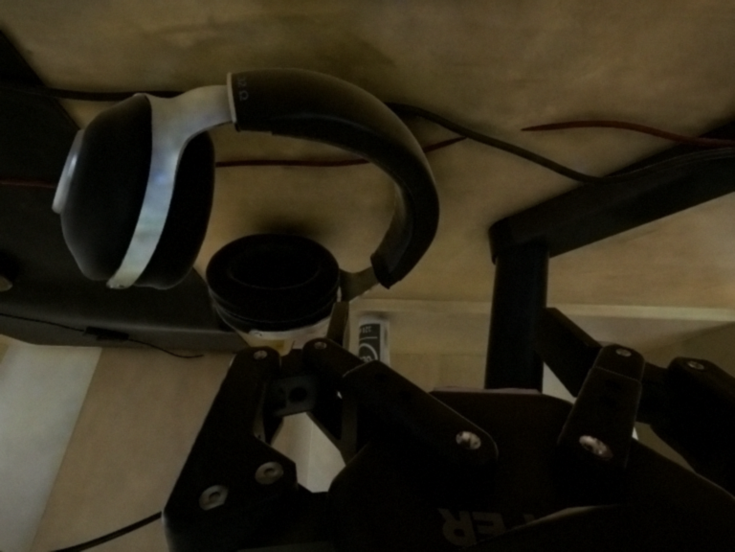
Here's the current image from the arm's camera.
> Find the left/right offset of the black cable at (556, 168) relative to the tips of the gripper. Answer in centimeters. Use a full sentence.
The left/right gap between the gripper fingers and the black cable at (556, 168) measures 7.5 centimeters right.
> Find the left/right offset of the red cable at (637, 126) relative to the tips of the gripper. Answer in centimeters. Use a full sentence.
The left/right gap between the gripper fingers and the red cable at (637, 126) measures 11.7 centimeters right.
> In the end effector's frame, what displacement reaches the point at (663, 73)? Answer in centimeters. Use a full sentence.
The fingertips will meet the point at (663, 73) after a gripper-frame move of 11.7 centimeters right, 11.3 centimeters up and 4.6 centimeters forward.
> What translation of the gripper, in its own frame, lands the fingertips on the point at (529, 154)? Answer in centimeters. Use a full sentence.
The fingertips will meet the point at (529, 154) after a gripper-frame move of 6.0 centimeters right, 7.4 centimeters up and 5.8 centimeters forward.
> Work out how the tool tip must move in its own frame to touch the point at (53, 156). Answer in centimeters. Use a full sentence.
The fingertips will meet the point at (53, 156) after a gripper-frame move of 25.0 centimeters left, 7.2 centimeters up and 8.7 centimeters forward.
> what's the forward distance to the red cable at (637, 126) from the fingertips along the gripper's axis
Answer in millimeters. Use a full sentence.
Along the gripper's pointing direction, the red cable at (637, 126) lies ahead of the fingertips by 56 millimeters.
